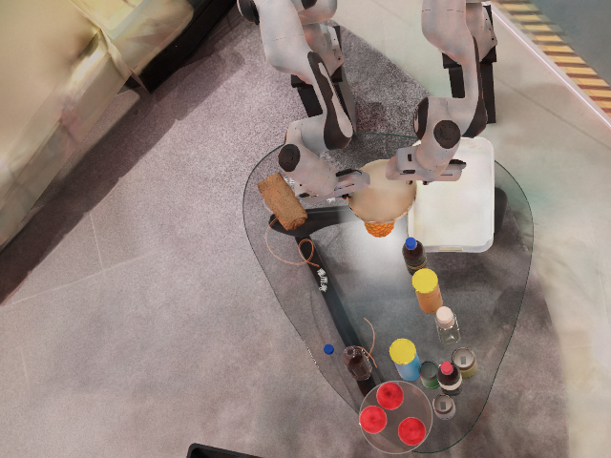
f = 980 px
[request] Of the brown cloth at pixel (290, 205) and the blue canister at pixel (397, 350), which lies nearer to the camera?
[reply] the blue canister
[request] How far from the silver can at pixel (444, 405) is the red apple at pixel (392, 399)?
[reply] approximately 0.14 m
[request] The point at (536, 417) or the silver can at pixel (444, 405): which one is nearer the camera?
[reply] the silver can at pixel (444, 405)
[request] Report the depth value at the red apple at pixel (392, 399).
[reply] approximately 2.73 m
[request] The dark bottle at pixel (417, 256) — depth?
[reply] approximately 2.77 m
